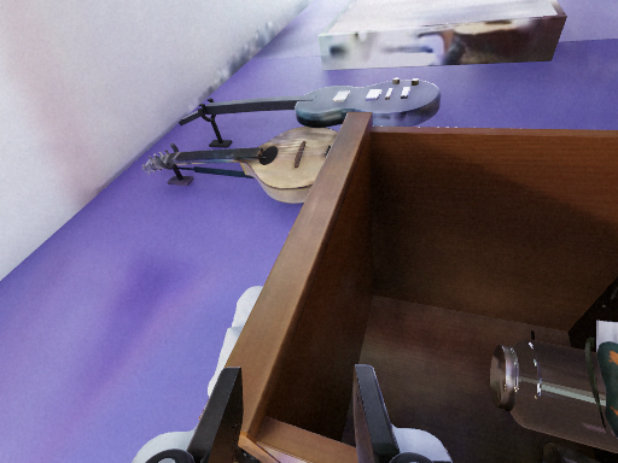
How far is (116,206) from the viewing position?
43.77 inches

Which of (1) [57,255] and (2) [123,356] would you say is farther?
(1) [57,255]

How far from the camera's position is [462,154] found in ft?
1.304

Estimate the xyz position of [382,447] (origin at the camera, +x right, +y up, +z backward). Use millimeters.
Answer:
(17, -51, -76)

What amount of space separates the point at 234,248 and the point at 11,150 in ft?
2.353

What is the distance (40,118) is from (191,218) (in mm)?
552

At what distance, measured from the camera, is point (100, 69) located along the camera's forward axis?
114.0cm

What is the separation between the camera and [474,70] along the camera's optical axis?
1.415 meters

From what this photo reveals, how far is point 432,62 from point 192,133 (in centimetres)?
115.8

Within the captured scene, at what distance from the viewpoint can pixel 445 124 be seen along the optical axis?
45.17 inches

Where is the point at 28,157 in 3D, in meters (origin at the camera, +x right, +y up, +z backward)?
(-0.848, 0.224, -0.967)

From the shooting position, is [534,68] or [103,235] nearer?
[103,235]

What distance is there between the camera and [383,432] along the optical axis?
8.0 cm

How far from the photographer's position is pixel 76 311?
2.665 feet

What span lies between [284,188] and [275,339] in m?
0.657

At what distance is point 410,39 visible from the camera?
146.3cm

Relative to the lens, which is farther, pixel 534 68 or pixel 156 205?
pixel 534 68
